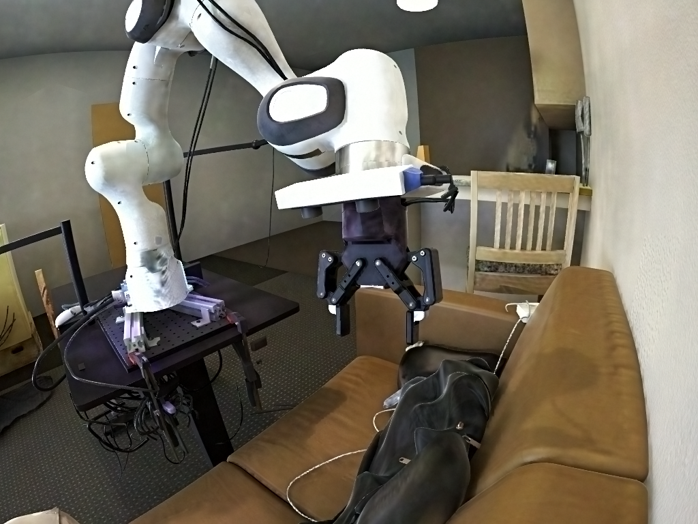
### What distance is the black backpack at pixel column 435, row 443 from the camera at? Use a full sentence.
The black backpack at pixel column 435, row 443 lies at roughly 0.317 m from the camera.

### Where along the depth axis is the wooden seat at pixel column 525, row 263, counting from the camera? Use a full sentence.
In camera coordinates, the wooden seat at pixel column 525, row 263 has a depth of 1.261 m.

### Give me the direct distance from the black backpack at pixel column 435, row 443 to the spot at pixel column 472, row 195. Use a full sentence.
distance from the black backpack at pixel column 435, row 443 to the spot at pixel column 472, row 195 is roughly 1.114 m

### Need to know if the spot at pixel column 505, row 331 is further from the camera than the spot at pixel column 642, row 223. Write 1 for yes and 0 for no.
1

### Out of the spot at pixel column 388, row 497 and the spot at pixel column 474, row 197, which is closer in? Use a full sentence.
Between the spot at pixel column 388, row 497 and the spot at pixel column 474, row 197, the one closer to the camera is the spot at pixel column 388, row 497.

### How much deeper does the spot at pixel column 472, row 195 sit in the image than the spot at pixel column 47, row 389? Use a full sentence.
The difference in camera distance, the spot at pixel column 472, row 195 minus the spot at pixel column 47, row 389, is 0.650 m.

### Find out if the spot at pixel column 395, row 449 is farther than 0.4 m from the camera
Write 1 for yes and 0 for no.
1

